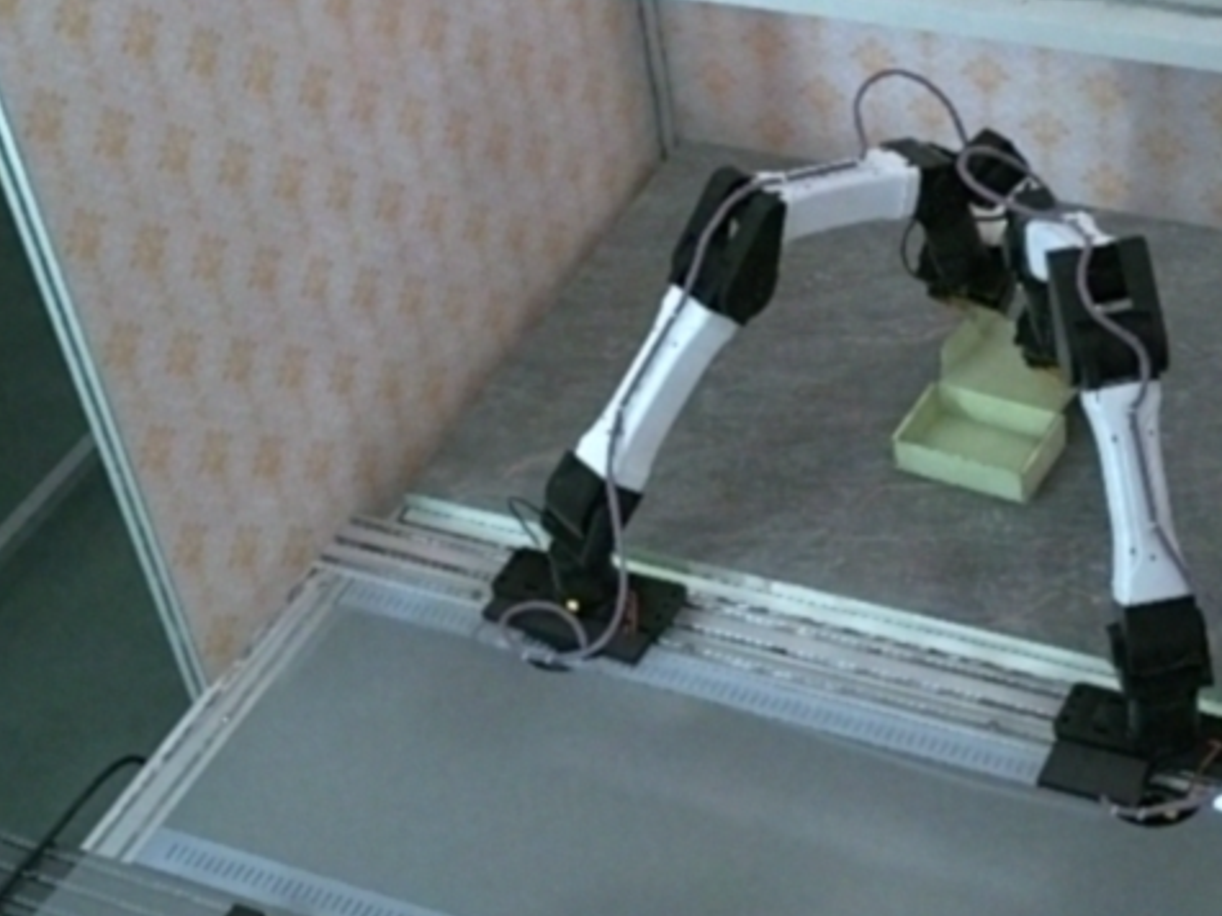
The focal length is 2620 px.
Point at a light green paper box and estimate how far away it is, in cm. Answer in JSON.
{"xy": [971, 369], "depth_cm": 281.7}
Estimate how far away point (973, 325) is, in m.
2.845
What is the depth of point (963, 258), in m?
2.729
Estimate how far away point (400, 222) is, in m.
2.793
